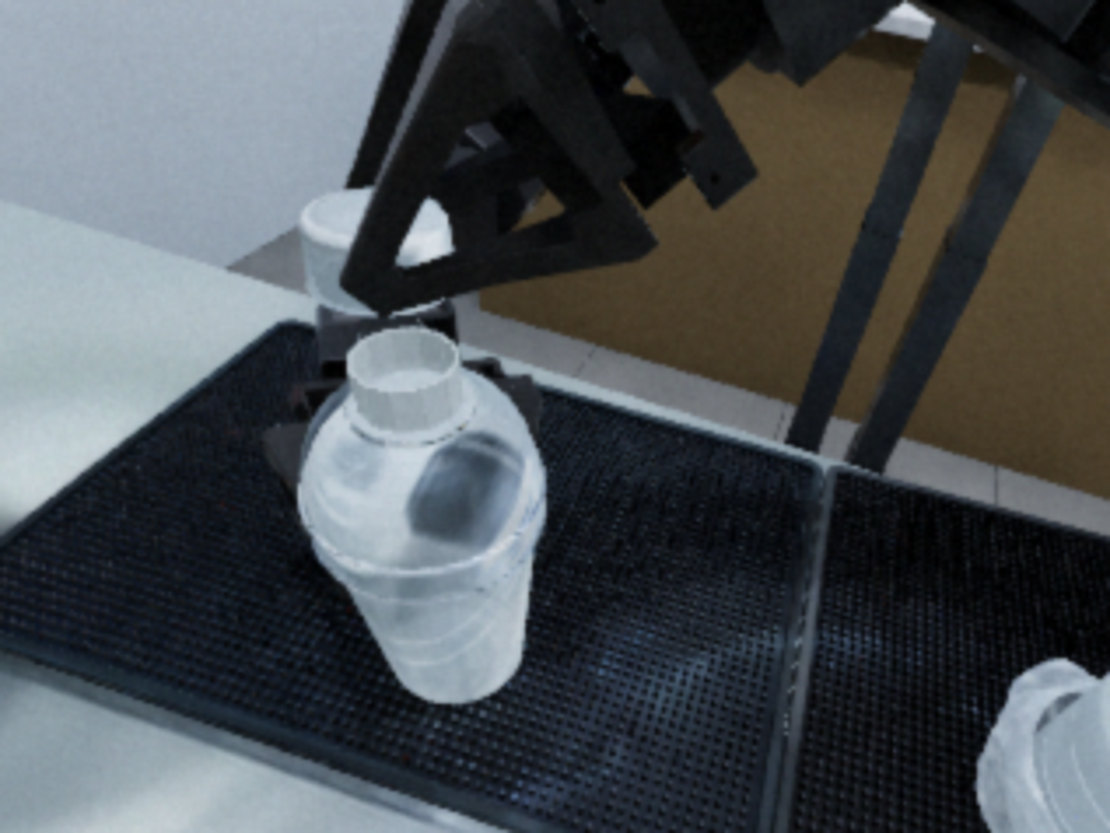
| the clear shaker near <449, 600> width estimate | 0.09 meters |
